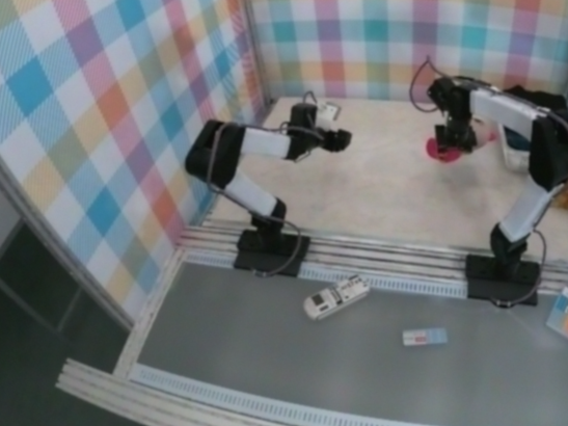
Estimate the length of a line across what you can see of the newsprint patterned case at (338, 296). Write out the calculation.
Physical size ≈ 16.6 cm
Edge pixels: (305, 313), (367, 282)
Size in the image = √((367 - 305)² + (313 - 282)²) = 69 px
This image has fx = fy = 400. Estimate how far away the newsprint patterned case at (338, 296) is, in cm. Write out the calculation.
Depth = focal length × physical size / size in the image = 400 × 16.6 / 69 = 96.2 cm
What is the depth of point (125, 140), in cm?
85.4
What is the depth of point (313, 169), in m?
1.28
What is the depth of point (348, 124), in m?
1.43
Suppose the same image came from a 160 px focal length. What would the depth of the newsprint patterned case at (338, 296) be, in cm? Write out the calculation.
Depth = focal length × physical size / size in the image = 160 × 16.6 / 69 = 38.5 cm
